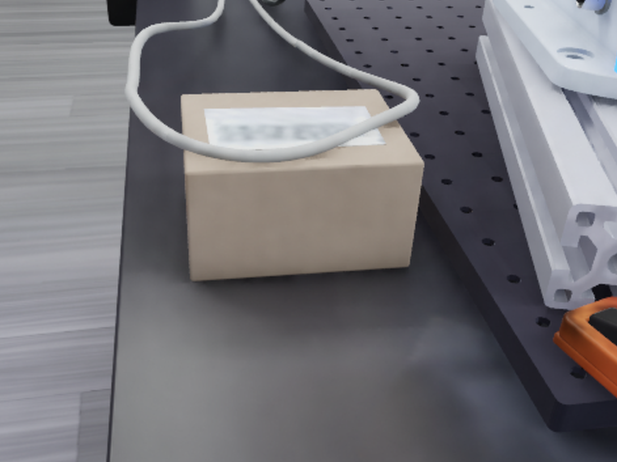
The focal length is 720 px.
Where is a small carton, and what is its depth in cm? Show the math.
Location: (315, 213)
Edge pixels: (186, 208), (420, 192)
Apparent size = √((420 − 186)² + (208 − 192)²) = 235 px
Actual size ≈ 9.1 cm
Distance from the camera = focal length × actual size / apparent size = 720 × 9.1 / 235 = 27.9 cm
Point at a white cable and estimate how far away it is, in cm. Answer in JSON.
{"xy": [385, 85], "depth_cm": 35.5}
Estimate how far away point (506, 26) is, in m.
0.404
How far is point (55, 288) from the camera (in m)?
1.404
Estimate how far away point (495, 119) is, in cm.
39.0
